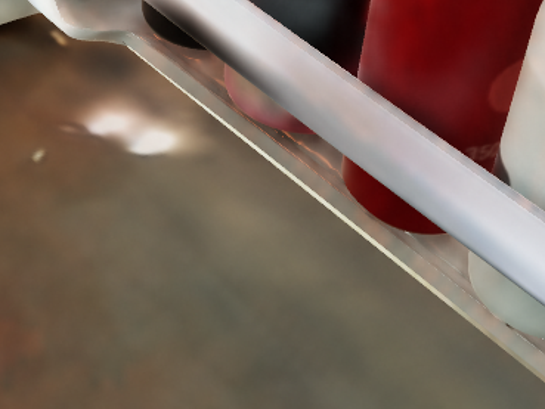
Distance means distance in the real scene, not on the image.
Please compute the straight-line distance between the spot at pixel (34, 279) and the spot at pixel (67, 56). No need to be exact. 17cm.
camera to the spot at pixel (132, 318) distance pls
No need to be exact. 55cm.
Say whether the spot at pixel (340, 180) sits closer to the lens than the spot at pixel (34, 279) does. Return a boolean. True
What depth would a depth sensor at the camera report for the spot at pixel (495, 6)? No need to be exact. 38cm.
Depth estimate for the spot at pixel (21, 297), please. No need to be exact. 55cm.
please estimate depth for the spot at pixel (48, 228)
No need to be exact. 58cm.
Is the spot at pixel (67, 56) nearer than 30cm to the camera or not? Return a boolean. False
